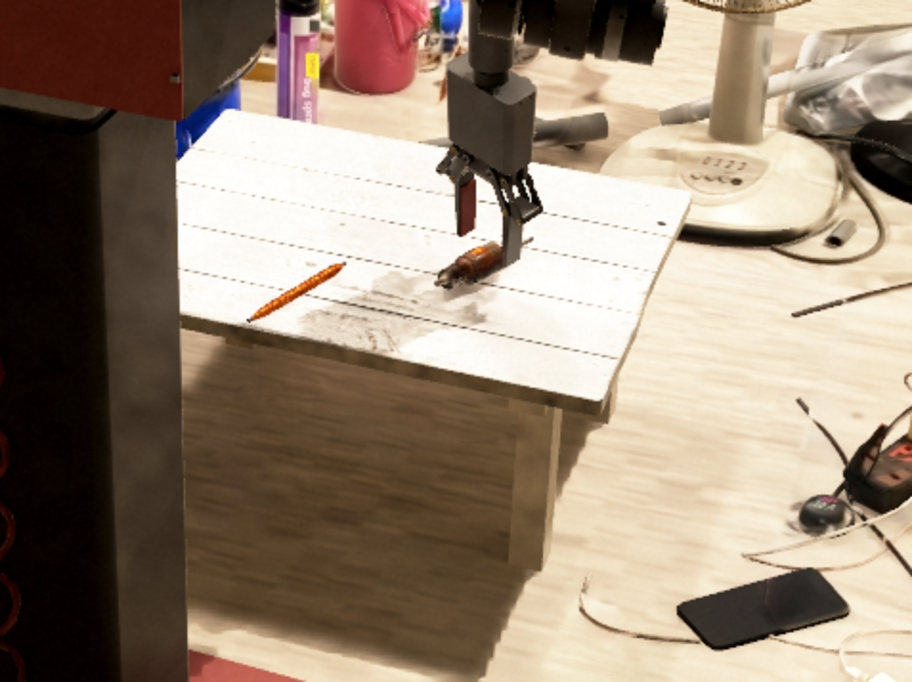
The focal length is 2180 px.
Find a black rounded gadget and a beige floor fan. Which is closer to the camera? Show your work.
Black rounded gadget: pixel (821, 511), depth ≈ 244.1 cm
Beige floor fan: pixel (798, 186), depth ≈ 309.4 cm
Compare the depths: 244.1 < 309.4
Closer to the camera: black rounded gadget
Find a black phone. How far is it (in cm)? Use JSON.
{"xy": [742, 621], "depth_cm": 229.8}
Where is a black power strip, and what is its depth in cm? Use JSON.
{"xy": [886, 474], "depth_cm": 249.1}
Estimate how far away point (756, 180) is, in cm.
309.6
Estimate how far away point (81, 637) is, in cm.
179.5
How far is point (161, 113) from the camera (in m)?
1.521
